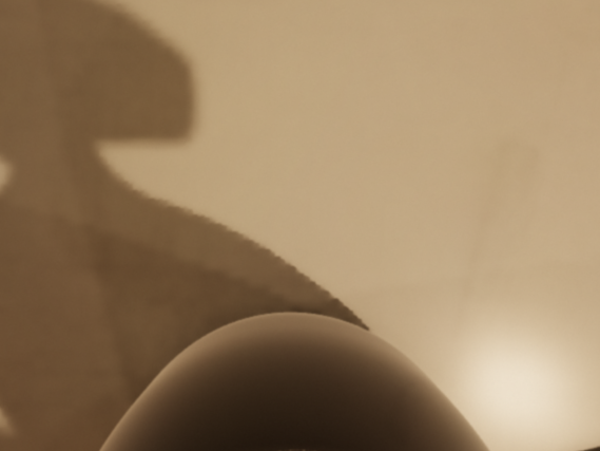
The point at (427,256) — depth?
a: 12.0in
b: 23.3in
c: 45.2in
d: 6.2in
a: 12.0in
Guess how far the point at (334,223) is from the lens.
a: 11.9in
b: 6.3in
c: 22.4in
a: 11.9in
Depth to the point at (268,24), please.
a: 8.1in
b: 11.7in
b: 11.7in
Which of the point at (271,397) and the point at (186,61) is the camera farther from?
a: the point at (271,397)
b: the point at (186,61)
b: the point at (186,61)
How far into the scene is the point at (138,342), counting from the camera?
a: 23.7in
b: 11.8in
b: 11.8in
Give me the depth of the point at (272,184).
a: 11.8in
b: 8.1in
a: 11.8in
